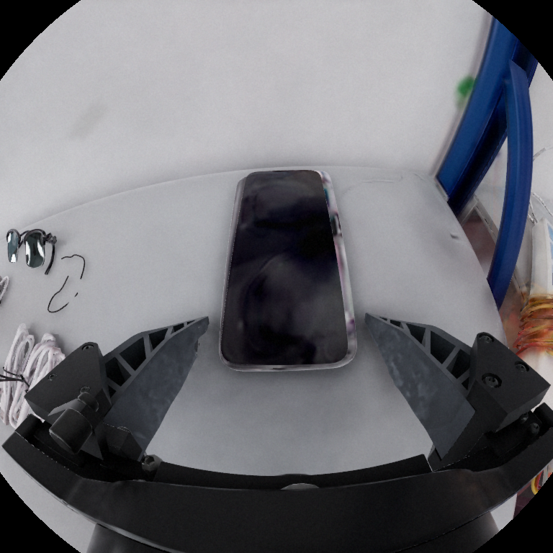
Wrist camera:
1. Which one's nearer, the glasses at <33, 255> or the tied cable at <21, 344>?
the tied cable
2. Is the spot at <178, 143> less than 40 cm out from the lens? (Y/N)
Y
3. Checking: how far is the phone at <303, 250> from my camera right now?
about 13.5 cm
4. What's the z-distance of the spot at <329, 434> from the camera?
about 9.6 cm
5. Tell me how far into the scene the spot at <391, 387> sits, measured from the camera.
about 10.5 cm
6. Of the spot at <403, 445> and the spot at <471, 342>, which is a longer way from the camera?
the spot at <471, 342>
